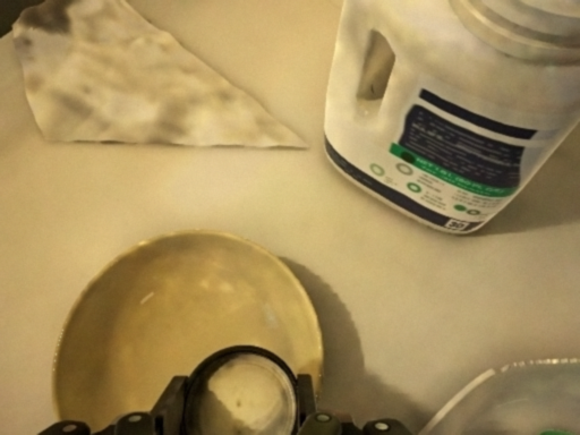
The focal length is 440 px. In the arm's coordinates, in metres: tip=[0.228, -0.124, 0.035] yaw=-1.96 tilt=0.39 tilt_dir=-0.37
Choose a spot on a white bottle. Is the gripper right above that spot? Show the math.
White bottle: at (421, 97)
Where the gripper would land: (258, 390)
Gap right in the picture: about 0.082 m
Gap up in the picture: about 0.129 m
Picture right, in the arm's axes = (cos(yaw), sin(yaw)) = (cos(-1.96), sin(-1.96)) = (-0.379, -0.925)
Picture up, in the arm's axes = (-sin(yaw), cos(yaw)) = (0.925, -0.379)
Move = gap right * picture right + gap up * picture up = 0.082 * (-0.379, -0.925) + 0.129 * (0.925, -0.379) = (0.088, -0.125) m
Goal = tip + move = (0.228, -0.124) + (0.088, -0.125) = (0.316, -0.249) m
Length of the move = sqrt(0.088^2 + (-0.125)^2) = 0.153 m
Lined up (within 0.02 m)? 0.153 >= 0.02, so no
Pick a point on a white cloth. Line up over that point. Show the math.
White cloth: at (67, 65)
Where the gripper would land: (258, 390)
Gap right in the picture: about -0.154 m
Gap up in the picture: about 0.239 m
Picture right, in the arm's axes = (cos(yaw), sin(yaw)) = (cos(-1.96), sin(-1.96)) = (-0.379, -0.925)
Picture up, in the arm's axes = (-sin(yaw), cos(yaw)) = (0.925, -0.379)
Move = gap right * picture right + gap up * picture up = -0.154 * (-0.379, -0.925) + 0.239 * (0.925, -0.379) = (0.279, 0.052) m
Goal = tip + move = (0.228, -0.124) + (0.279, 0.052) = (0.507, -0.072) m
Length of the move = sqrt(0.279^2 + 0.052^2) = 0.284 m
Already lined up (within 0.02 m)? 0.284 >= 0.02, so no
